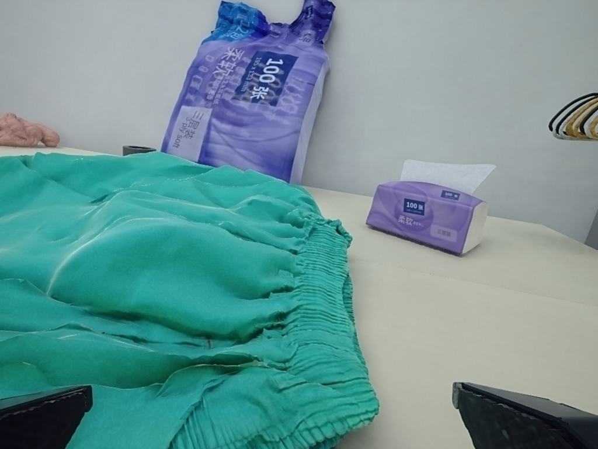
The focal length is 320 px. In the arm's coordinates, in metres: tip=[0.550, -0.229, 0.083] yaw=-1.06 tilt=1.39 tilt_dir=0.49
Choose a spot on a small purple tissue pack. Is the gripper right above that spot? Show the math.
Small purple tissue pack: pixel (438, 217)
Going straight down, the gripper lands: below the picture
Gap right in the picture ≈ 0.167 m
Gap up in the picture ≈ 0.296 m
Picture right, in the arm's axes = (cos(yaw), sin(yaw)) = (cos(-1.06), sin(-1.06)) = (0.489, -0.872)
Picture up, in the arm's axes = (-sin(yaw), cos(yaw)) = (0.872, 0.489)
Move = gap right × picture right + gap up × picture up = 0.167 × (0.489, -0.872) + 0.296 × (0.872, 0.489) = (0.340, -0.001) m
Goal = tip + move = (0.550, -0.229) + (0.340, -0.001) = (0.890, -0.230) m
Length of the move = √(0.340² + (-0.001)²) = 0.340 m
Lined up (within 0.02 m)? 0.340 ≥ 0.02, so no
